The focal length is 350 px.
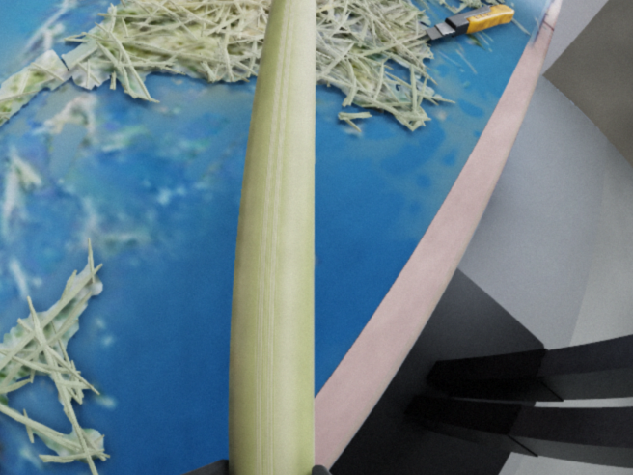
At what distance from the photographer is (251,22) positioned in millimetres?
215

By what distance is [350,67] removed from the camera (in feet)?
0.68

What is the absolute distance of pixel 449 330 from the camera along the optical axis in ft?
2.57

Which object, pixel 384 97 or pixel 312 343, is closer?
pixel 312 343

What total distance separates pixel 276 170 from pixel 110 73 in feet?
0.56

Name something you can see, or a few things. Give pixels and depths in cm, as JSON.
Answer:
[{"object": "pale green bamboo stalk", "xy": [283, 140], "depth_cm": 9.7}]

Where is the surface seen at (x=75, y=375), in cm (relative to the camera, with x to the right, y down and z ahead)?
(-10.5, 6.0, 12.2)

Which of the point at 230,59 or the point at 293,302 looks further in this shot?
the point at 230,59

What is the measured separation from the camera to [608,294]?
123.3cm

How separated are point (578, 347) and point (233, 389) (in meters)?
0.48

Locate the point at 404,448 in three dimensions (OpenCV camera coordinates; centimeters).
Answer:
(19.2, 46.5, 66.8)

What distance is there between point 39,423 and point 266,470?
0.417 ft

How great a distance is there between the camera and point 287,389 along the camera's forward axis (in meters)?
0.07

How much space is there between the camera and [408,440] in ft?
2.21

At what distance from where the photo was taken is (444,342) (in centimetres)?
77.0

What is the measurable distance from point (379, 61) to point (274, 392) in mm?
222

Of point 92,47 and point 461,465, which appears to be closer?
point 92,47

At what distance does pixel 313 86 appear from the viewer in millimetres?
114
